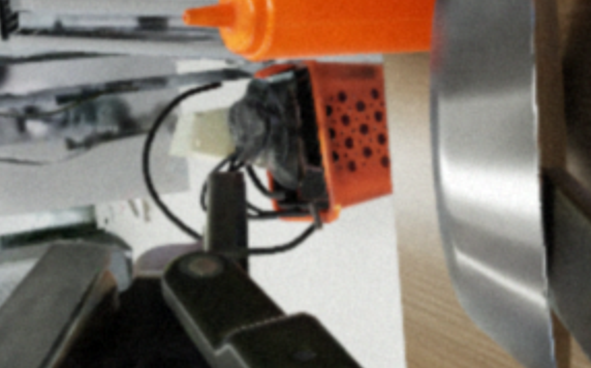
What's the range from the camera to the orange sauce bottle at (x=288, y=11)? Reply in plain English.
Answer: The depth of the orange sauce bottle at (x=288, y=11) is 27.8cm.
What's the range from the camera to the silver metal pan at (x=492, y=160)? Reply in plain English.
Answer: The depth of the silver metal pan at (x=492, y=160) is 16.4cm.
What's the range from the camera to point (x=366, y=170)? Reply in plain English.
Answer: The depth of point (x=366, y=170) is 156.0cm.
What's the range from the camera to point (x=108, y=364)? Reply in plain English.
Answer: The depth of point (x=108, y=364) is 11.3cm.
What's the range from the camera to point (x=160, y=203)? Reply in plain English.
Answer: The depth of point (x=160, y=203) is 149.2cm.
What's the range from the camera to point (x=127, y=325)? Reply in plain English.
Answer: The depth of point (x=127, y=325) is 11.5cm.
